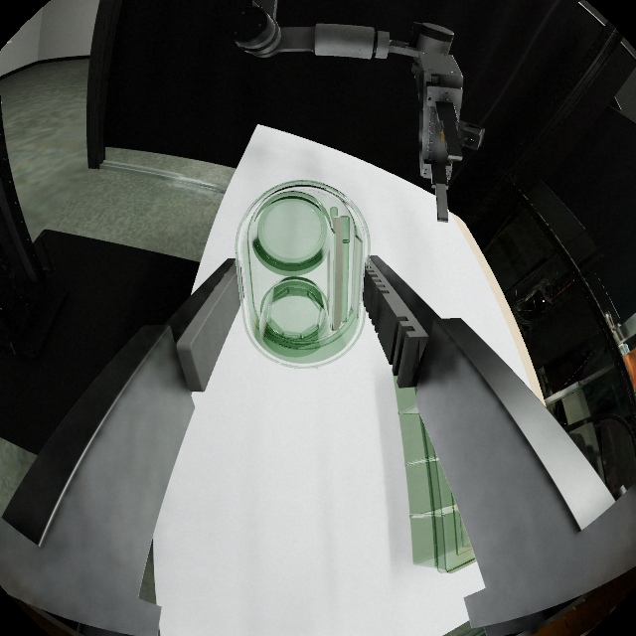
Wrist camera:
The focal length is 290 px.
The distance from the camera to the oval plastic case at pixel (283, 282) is 3.3 inches.
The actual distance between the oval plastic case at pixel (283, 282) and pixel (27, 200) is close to 66.3 inches.
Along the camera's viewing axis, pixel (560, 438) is 0.8 inches out.
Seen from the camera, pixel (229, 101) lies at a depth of 39.5 inches.
